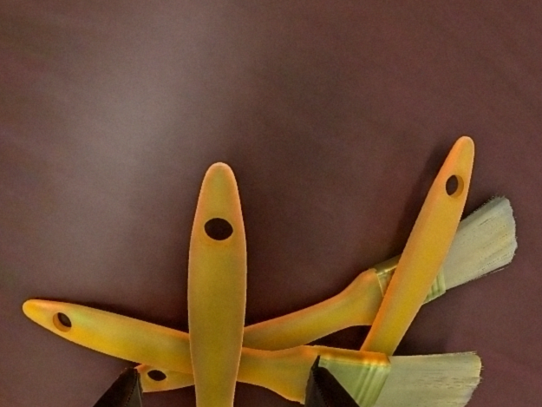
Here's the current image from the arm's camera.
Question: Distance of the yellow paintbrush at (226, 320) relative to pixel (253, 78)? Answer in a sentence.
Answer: The distance of pixel (253, 78) from the yellow paintbrush at (226, 320) is about 7.5 cm.

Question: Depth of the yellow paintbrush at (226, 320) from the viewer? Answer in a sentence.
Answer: In this image, the depth of the yellow paintbrush at (226, 320) is roughly 10.0 cm.

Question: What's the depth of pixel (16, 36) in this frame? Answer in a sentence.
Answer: As far as I can tell, pixel (16, 36) is 10.0 cm from the camera.

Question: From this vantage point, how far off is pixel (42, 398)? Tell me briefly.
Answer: Pixel (42, 398) is at a depth of 11.9 cm.

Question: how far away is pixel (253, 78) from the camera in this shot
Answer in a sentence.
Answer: Relative to the camera, pixel (253, 78) sits at a depth of 11.8 cm.

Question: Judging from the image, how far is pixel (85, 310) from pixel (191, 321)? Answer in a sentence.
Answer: The actual distance between pixel (85, 310) and pixel (191, 321) is close to 4.0 cm.

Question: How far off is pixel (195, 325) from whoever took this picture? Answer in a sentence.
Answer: From where the picture was taken, pixel (195, 325) is about 10.1 cm away.

